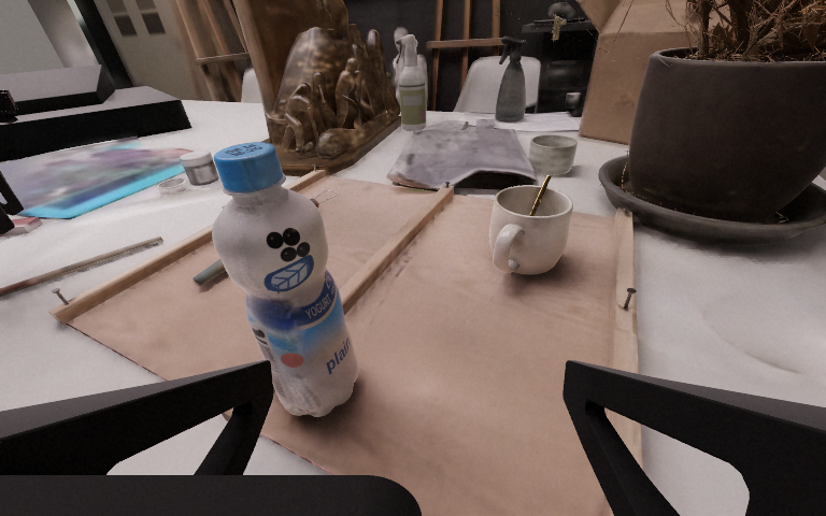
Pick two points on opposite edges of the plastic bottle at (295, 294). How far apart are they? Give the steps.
Actual span ≈ 5.7 cm
Endpoints: (246, 307), (336, 285)
Span in pixels = √((336 − 246)² + (307 − 285)²) = 93 px
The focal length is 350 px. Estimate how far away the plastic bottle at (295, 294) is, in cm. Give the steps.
Distance = focal length × actual span / span in pixels = 350 × 5.7 / 93 = 21.5 cm
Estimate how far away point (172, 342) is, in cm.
35.0
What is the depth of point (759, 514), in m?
0.053
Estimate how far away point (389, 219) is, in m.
0.540
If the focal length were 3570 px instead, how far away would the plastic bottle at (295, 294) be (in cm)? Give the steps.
Distance = focal length × actual span / span in pixels = 3570 × 5.7 / 93 = 218.8 cm
